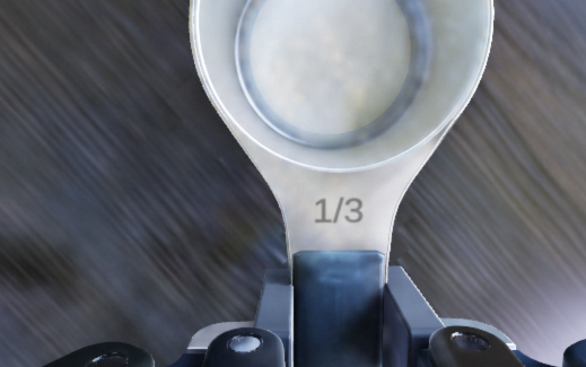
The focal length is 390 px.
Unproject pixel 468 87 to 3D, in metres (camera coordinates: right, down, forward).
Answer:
(0.038, -0.021, 0.086)

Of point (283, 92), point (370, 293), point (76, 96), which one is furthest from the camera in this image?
point (76, 96)

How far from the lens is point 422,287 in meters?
0.148

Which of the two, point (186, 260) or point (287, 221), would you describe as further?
point (186, 260)

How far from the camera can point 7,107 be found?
140 mm

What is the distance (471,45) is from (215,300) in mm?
119

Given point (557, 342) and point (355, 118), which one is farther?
point (557, 342)

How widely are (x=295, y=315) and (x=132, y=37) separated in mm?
109

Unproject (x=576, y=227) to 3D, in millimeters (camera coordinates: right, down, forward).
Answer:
(106, 17, 145)

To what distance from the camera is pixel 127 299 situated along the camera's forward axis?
14.8cm

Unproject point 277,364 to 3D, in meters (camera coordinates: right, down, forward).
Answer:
(-0.002, 0.025, 0.055)

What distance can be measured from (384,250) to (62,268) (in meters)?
0.122

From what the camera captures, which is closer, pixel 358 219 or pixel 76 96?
pixel 358 219

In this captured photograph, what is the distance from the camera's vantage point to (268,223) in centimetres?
14.5

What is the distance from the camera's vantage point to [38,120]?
141mm

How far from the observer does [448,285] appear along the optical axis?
0.484ft

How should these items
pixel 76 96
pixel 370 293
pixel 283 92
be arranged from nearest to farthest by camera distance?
pixel 370 293
pixel 283 92
pixel 76 96

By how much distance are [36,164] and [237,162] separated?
7.2 centimetres

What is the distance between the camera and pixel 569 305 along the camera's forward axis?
0.488ft

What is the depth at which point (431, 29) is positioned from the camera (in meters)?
0.108

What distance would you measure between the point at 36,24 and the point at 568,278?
21.3cm

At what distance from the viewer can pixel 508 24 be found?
137 mm

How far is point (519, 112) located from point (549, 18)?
0.033 meters
